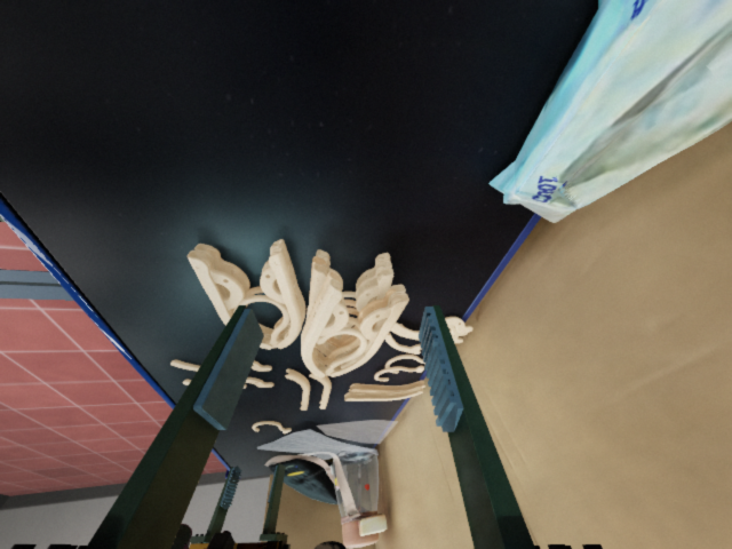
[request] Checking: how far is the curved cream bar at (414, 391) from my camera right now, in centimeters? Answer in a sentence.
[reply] The distance between the lens and the curved cream bar at (414, 391) is 39.5 centimetres.
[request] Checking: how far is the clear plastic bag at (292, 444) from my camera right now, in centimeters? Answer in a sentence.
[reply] The distance between the lens and the clear plastic bag at (292, 444) is 52.0 centimetres.
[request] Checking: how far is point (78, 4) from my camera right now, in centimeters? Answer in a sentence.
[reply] The distance between the lens and point (78, 4) is 10.3 centimetres.
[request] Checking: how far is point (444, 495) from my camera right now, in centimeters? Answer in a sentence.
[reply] The distance between the lens and point (444, 495) is 34.7 centimetres.
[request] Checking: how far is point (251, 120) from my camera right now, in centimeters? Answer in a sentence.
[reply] The distance between the lens and point (251, 120) is 13.8 centimetres.
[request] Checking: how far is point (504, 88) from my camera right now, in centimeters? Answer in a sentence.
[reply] The distance between the lens and point (504, 88) is 14.4 centimetres.
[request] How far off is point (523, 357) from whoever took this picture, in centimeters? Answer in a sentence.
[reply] The camera sees point (523, 357) at a depth of 24.0 centimetres.
